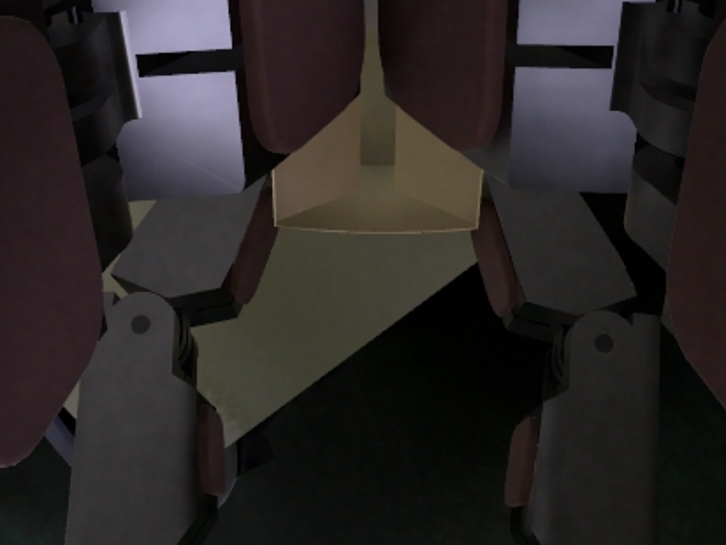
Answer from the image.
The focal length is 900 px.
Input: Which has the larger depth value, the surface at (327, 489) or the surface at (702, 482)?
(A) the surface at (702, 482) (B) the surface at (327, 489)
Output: (B)
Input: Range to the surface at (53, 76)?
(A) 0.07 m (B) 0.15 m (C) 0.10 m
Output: (A)
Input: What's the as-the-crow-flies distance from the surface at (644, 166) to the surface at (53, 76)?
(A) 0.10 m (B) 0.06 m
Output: (B)
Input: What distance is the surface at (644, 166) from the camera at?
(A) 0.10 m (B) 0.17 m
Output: (A)
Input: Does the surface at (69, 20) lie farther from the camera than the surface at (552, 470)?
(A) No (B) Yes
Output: (A)
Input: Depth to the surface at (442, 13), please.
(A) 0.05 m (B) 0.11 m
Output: (B)
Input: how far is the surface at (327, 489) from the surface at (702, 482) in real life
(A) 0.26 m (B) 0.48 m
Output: (B)
